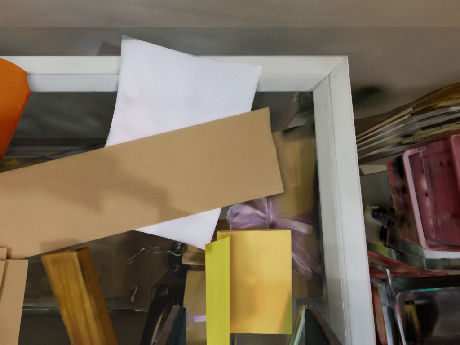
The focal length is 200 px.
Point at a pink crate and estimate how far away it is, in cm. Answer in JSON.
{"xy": [404, 177], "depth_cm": 45.7}
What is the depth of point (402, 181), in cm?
46.2
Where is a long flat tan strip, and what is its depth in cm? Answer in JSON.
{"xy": [51, 214], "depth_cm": 23.3}
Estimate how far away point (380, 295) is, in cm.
59.7
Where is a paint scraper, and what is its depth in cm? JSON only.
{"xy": [84, 323], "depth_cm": 20.0}
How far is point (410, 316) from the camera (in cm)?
64.5
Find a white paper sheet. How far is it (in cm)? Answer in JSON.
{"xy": [164, 87], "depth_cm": 24.6}
